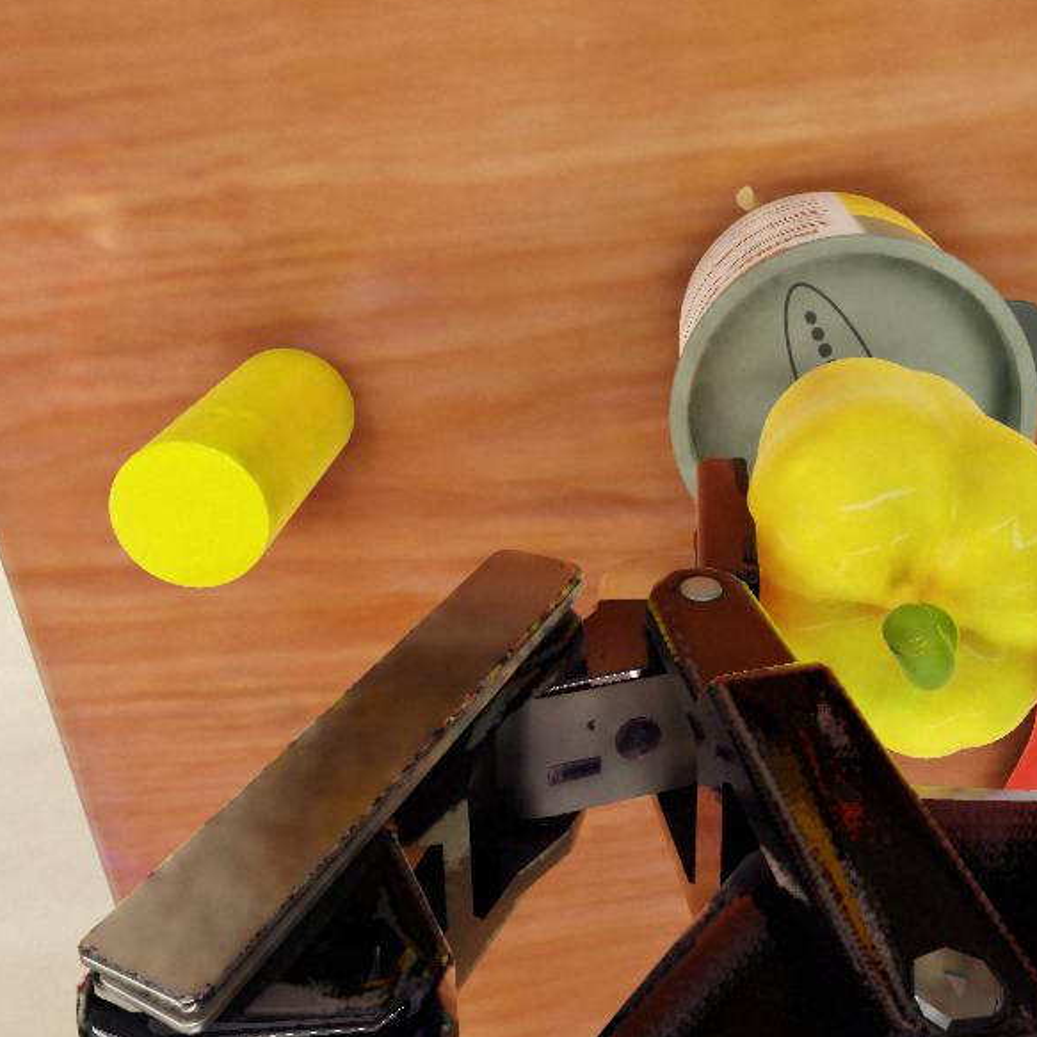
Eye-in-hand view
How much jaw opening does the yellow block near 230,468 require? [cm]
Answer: 2.8 centimeters.
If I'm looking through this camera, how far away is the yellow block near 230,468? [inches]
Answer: 8.1 inches.
